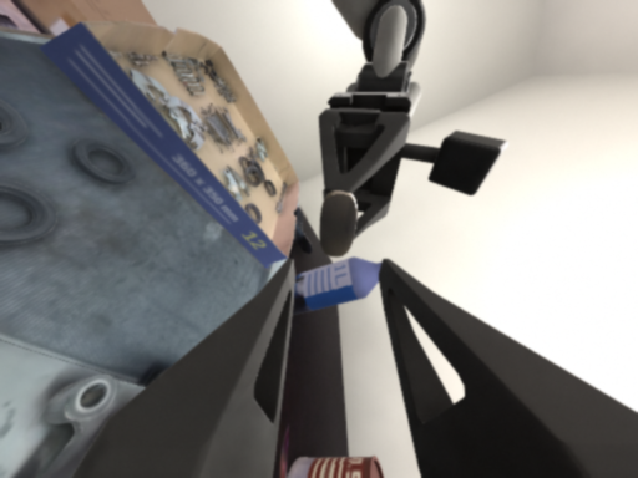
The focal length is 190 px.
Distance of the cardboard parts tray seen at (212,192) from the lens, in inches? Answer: 10.6in.
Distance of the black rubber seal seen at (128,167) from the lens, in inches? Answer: 8.0in.
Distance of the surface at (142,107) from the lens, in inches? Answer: 7.9in.
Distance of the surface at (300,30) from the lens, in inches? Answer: 54.8in.
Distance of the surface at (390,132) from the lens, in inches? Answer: 5.1in.
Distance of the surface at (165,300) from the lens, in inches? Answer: 7.9in.
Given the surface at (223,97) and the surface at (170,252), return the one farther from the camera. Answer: The surface at (223,97).
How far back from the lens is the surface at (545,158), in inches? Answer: 34.2in.
